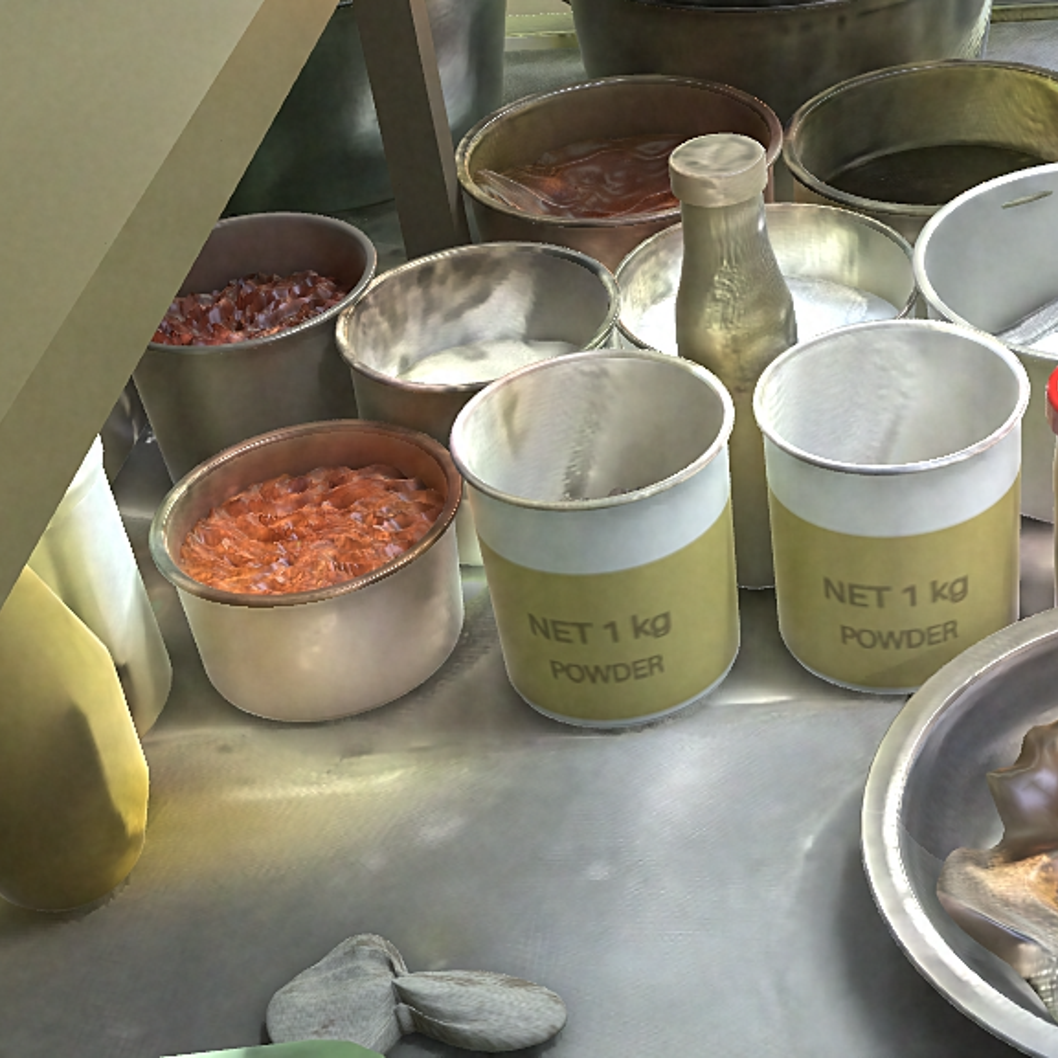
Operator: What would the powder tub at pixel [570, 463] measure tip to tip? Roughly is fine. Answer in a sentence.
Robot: The estimated length of the powder tub at pixel [570, 463] is 7 inches.
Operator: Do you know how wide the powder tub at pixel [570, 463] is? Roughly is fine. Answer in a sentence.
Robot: Measured across, the powder tub at pixel [570, 463] comes to 4 inches.
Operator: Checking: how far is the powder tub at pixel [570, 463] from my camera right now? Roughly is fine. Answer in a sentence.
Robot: The photo places the powder tub at pixel [570, 463] at a depth of 38 inches.
